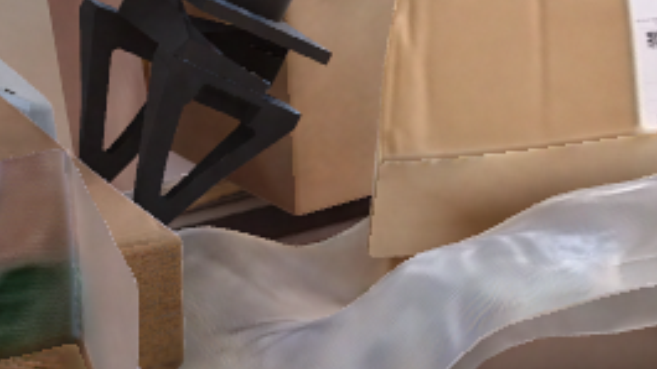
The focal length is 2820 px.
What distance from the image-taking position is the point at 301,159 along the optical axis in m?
1.34

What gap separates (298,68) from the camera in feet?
4.32

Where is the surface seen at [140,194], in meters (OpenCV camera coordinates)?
(-0.079, 0.004, 1.185)

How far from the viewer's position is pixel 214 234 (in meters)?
1.21

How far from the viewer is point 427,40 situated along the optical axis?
45.86 inches

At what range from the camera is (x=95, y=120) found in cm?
123.2

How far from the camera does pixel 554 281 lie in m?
1.05

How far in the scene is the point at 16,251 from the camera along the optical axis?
2.901 feet

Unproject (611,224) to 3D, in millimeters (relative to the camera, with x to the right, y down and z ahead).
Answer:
(106, 15, 1069)

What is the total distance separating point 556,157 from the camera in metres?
1.11

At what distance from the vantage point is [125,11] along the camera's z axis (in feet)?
3.95
